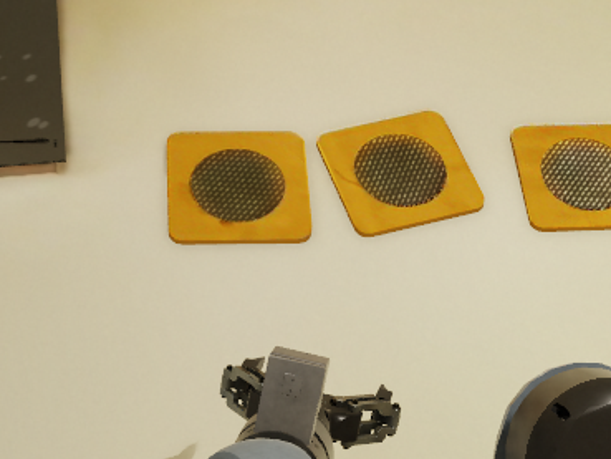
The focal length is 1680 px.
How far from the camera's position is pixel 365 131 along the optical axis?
1823 millimetres

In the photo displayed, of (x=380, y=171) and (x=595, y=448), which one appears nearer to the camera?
(x=595, y=448)

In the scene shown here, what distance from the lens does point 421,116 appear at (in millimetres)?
1842

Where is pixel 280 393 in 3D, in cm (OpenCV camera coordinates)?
(-1.8, 11.8, 121.3)

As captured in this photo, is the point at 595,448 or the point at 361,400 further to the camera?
the point at 361,400

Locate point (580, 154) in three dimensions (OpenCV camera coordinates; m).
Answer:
(0.300, -0.081, 1.827)

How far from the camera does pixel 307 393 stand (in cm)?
121.0

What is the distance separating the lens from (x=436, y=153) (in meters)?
1.813

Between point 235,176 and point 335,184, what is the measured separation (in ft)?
0.344

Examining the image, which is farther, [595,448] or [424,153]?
[424,153]

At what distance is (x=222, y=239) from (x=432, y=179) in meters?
0.240

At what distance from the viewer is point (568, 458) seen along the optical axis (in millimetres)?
943

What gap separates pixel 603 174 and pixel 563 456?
906mm

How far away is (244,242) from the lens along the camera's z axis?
5.656 ft

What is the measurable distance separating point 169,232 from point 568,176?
435 mm

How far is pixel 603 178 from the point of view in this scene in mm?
1809

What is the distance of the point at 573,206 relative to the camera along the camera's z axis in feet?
5.839
